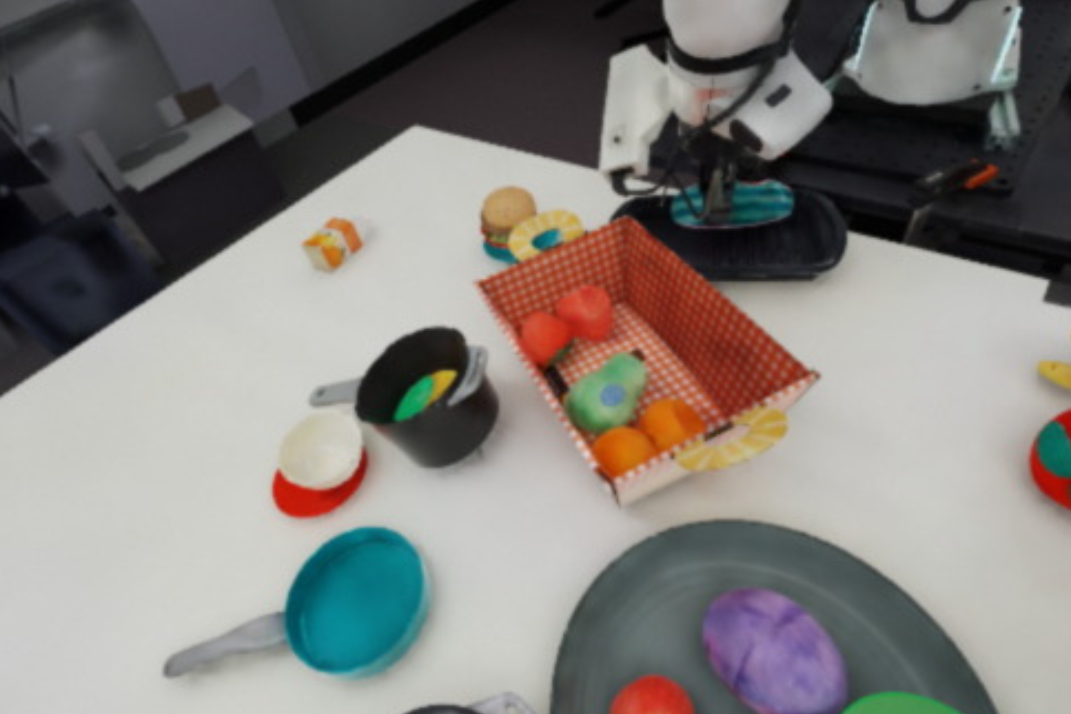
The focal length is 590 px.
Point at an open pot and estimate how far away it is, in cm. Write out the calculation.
Position in the image: (455, 433)
Endpoints: (385, 440), (449, 328)
Apparent size = √((449 - 385)² + (440 - 328)²) = 129 px
Actual size ≈ 11.9 cm
Distance = focal length × actual size / apparent size = 590 × 11.9 / 129 = 54.4 cm
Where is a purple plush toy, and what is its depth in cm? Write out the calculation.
Position in the image: (783, 675)
Endpoints: (736, 697), (813, 619)
Apparent size = √((813 - 736)² + (697 - 619)²) = 110 px
Actual size ≈ 6.5 cm
Distance = focal length × actual size / apparent size = 590 × 6.5 / 110 = 34.9 cm
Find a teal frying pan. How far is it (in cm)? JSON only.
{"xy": [344, 637], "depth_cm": 46.3}
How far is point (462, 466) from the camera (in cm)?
55.4
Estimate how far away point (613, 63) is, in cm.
55.8
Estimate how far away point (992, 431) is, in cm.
47.5
